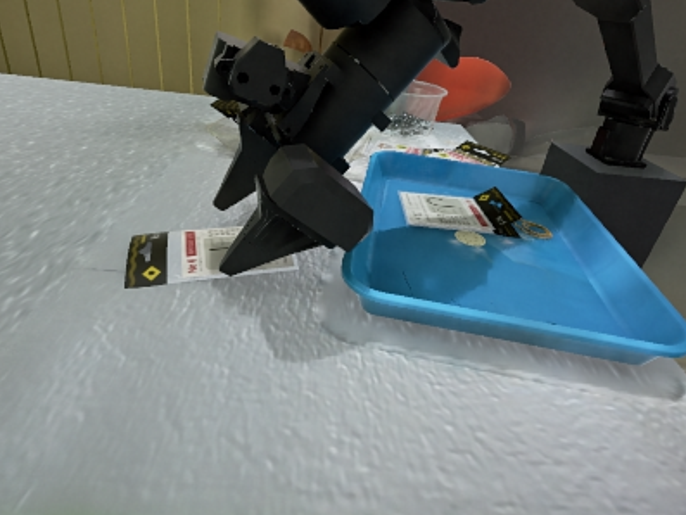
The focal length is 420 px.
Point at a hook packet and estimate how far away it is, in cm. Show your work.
Position in the image: (460, 215)
Edges: (404, 211), (514, 207)
Apparent span = √((514 − 404)² + (211 − 207)²) = 110 px
Actual span ≈ 10.5 cm
Distance = focal length × actual span ÷ apparent span = 420 × 10.5 ÷ 110 = 40.1 cm
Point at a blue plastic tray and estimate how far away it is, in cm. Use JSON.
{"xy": [593, 318], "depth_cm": 29.1}
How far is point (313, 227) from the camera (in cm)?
21.9
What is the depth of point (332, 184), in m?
0.213
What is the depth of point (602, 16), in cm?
45.8
